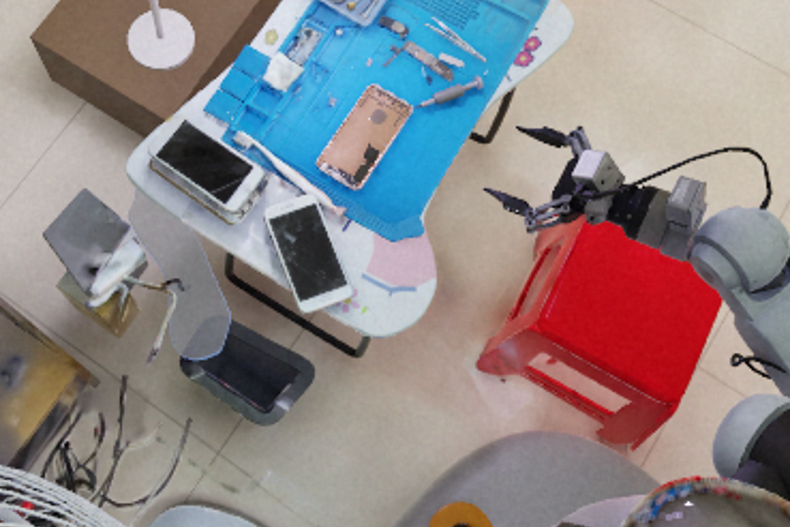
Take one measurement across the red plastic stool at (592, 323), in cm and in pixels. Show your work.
True span ≈ 30.8 cm
Edge pixels: (520, 287), (693, 373)
Apparent span = √((693 − 520)² + (373 − 287)²) = 193 px
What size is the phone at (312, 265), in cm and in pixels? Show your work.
True span ≈ 15.5 cm
Edge pixels: (288, 201), (328, 306)
Apparent span = √((328 − 288)² + (306 − 201)²) = 112 px
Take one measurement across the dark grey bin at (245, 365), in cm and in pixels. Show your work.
True span ≈ 12.0 cm
Edge pixels: (224, 402), (267, 338)
Apparent span = √((267 − 224)² + (402 − 338)²) = 77 px
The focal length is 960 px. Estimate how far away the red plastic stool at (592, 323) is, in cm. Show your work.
Depth = focal length × true span ÷ apparent span = 960 × 30.8 ÷ 193 = 153.2 cm
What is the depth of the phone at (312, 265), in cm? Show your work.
Depth = focal length × true span ÷ apparent span = 960 × 15.5 ÷ 112 = 132.9 cm
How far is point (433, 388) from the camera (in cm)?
168.9
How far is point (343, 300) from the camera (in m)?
1.295
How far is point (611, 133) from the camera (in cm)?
182.9
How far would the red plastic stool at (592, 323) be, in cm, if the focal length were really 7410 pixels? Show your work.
Depth = focal length × true span ÷ apparent span = 7410 × 30.8 ÷ 193 = 1182.5 cm
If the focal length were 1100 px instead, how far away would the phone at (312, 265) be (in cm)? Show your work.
Depth = focal length × true span ÷ apparent span = 1100 × 15.5 ÷ 112 = 152.2 cm
